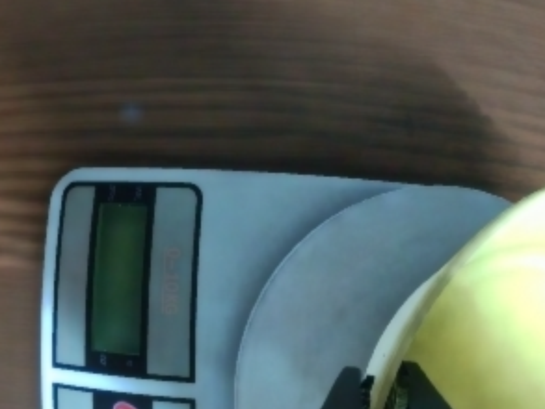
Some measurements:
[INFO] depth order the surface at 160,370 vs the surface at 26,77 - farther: the surface at 26,77
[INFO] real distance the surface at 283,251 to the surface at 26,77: 143 mm
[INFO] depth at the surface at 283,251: 162 mm
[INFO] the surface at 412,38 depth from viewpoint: 208 mm
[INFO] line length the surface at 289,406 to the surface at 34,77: 174 mm
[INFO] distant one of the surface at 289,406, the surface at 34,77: the surface at 34,77
